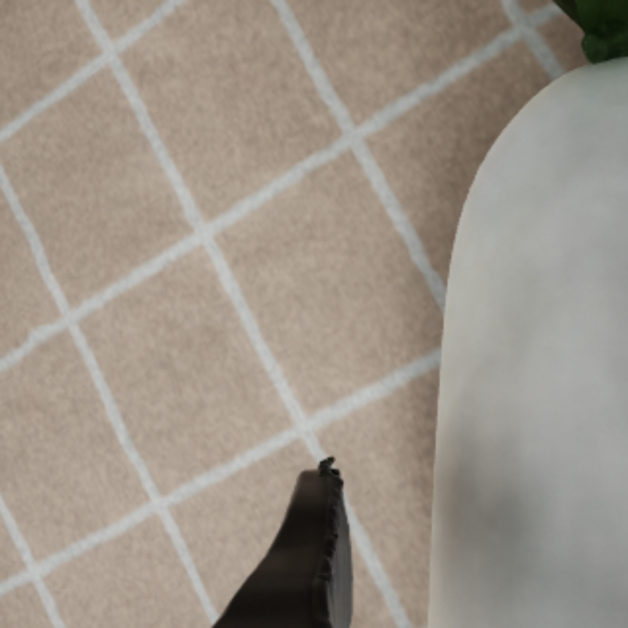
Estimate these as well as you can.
Question: Which way to the surface at column 218, row 501 from the tool tip, left or right?
Answer: left

Question: Which way to the surface at column 191, row 532 from the tool tip, left or right?
Answer: left

Question: Still short of the surface at column 218, row 501 after the jaws advance 11cm straight ahead?
Answer: nope

Question: How much higher or lower than the tool line is the surface at column 191, row 532, as seen by the wrist camera? I need it in cm. Round it. Use signs: + is down.
Answer: 4

Question: Measured only along the gripper's pointing direction, how far away from the fingertips is the surface at column 191, row 532? I need it in cm. Round it.
Answer: 6

